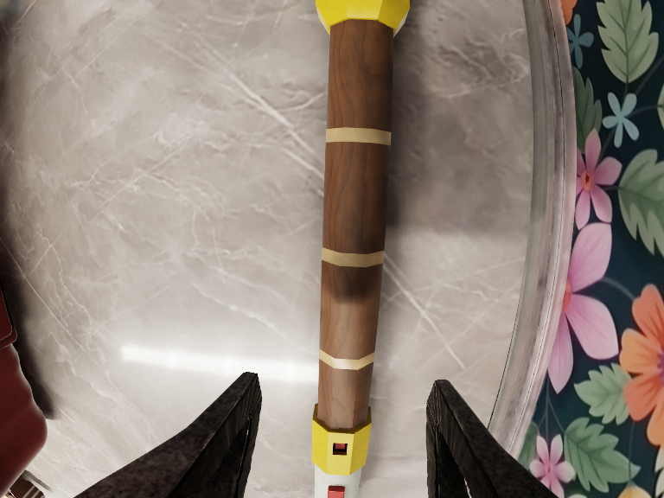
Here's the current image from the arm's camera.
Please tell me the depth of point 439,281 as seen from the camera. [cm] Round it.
Point 439,281 sits 15 cm from the camera.

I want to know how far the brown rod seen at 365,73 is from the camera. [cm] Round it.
The camera depth at the brown rod seen at 365,73 is 11 cm.

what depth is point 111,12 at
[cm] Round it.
Seen from the camera, point 111,12 lies at a depth of 13 cm.

